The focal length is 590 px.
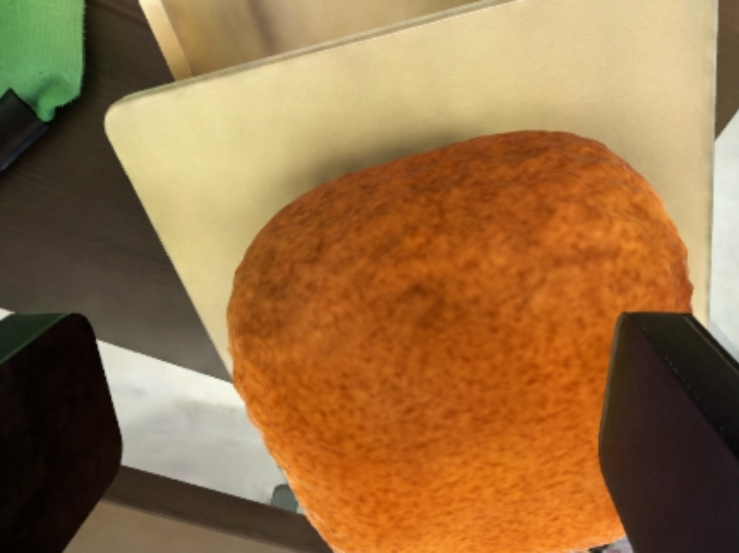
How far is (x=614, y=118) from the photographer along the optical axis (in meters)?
0.143

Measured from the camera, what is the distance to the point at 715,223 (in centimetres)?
102.6

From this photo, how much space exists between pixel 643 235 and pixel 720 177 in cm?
106.6

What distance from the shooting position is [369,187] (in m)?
0.116

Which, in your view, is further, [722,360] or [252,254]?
[252,254]

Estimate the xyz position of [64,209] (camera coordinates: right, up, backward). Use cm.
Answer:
(-13.9, 3.0, -28.7)

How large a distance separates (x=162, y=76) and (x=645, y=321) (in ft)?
0.797

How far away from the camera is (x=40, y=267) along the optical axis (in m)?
0.303

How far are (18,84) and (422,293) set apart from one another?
226mm

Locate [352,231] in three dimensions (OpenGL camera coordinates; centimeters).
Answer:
(-0.3, 0.8, -10.5)

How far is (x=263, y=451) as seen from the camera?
4.454 ft

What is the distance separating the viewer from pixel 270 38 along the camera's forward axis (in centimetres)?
23.6

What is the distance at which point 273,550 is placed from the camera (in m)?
0.204

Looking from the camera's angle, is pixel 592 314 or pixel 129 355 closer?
pixel 592 314

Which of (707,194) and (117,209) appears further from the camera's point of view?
(117,209)

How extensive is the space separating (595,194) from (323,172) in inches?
3.03

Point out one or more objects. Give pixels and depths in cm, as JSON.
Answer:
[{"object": "puffy orange square", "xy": [395, 329], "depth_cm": 10.0}]

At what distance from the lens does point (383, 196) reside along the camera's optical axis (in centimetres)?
11.1
